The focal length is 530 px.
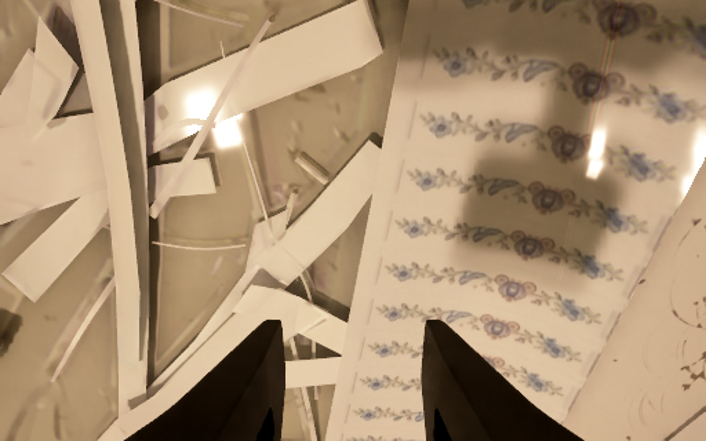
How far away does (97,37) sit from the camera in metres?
0.149

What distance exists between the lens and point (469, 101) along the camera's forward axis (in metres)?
0.173

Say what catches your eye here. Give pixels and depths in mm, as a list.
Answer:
- thin paper scrap (82, 328): 224 mm
- paper offcut (48, 244): 205 mm
- snippet (301, 376): 233 mm
- short offcut (15, 90): 175 mm

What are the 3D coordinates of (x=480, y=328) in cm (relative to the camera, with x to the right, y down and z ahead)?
(5.3, 4.5, 22.0)

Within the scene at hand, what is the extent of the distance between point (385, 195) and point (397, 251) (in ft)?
0.084

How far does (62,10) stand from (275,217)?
9.6cm

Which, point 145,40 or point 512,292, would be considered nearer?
point 145,40

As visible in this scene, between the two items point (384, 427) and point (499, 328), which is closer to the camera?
point (499, 328)

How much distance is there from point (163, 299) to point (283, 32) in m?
0.122

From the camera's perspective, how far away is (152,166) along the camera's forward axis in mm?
193

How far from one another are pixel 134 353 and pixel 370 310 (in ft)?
0.333

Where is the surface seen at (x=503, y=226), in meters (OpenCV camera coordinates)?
(0.056, 0.002, 0.195)

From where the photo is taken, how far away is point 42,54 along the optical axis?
0.546ft

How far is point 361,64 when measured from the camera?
171 mm

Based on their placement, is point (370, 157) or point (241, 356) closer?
point (241, 356)

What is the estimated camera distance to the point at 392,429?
10.00 inches

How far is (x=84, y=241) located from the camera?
0.204m

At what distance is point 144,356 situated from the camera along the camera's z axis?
0.750ft
